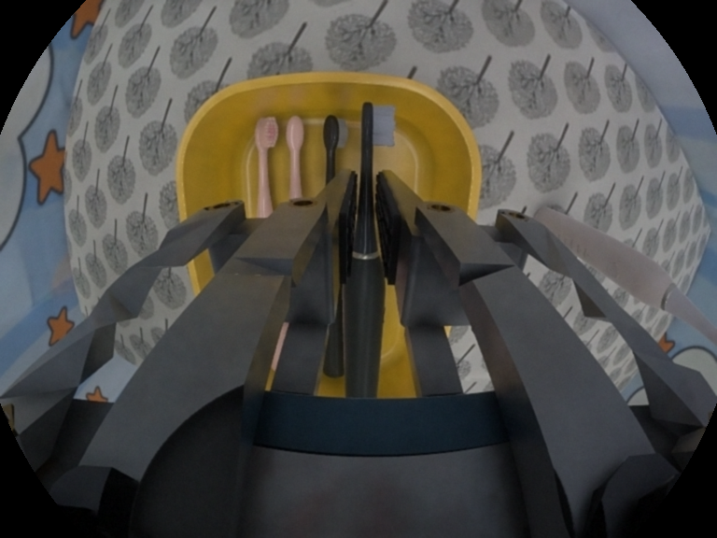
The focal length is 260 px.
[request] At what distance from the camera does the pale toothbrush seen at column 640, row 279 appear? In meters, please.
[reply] ~0.078 meters
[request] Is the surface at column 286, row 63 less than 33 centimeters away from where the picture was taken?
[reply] yep
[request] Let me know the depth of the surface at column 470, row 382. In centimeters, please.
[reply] ~26.5 centimeters
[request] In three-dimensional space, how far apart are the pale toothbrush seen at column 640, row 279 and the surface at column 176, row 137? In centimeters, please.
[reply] ~32.6 centimeters
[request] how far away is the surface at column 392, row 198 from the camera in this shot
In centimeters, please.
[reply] ~7.7 centimeters
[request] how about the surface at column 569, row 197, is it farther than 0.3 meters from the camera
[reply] nope
